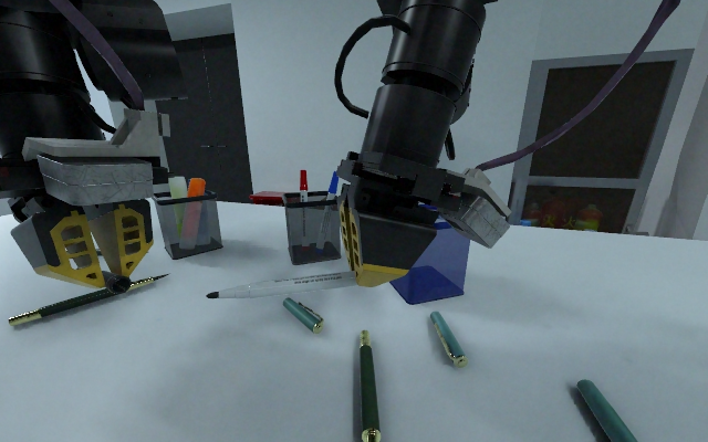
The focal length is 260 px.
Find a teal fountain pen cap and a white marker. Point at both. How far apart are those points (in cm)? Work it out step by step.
Teal fountain pen cap: pixel (615, 427), depth ≈ 16.0 cm
White marker: pixel (248, 290), depth ≈ 18.5 cm
Gap across the image ≈ 25.0 cm
Depth gap = 18.5 - 16.0 = 2.5 cm
Straight-line distance = √(gap across the image² + depth gap²) = √(25.0² + 2.5²) = 25.1 cm
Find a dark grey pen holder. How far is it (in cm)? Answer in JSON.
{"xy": [316, 235], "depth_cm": 39.4}
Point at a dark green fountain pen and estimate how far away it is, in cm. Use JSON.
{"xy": [368, 414], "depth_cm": 16.6}
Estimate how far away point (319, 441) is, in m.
0.162
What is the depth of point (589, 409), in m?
0.181
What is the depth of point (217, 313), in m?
0.285
